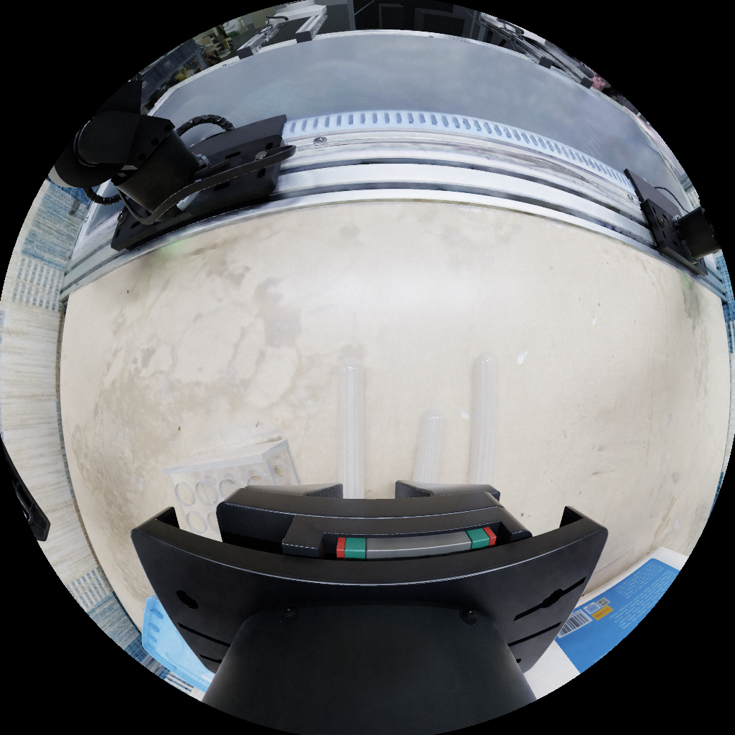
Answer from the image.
Input: Tell me how far into the scene the point at [365, 477] sits, measured from the camera. I need it in inches.
Output: 5.5
Input: Give the depth of the point at [81, 425] relative to the camera. I need it in inches.
Output: 6.1
Input: How far into the scene is the point at [226, 430], counting from the camera in inches?
Output: 5.8
Input: Find the depth of the test tube near [353, 404]. I need it in inches.
Output: 5.1
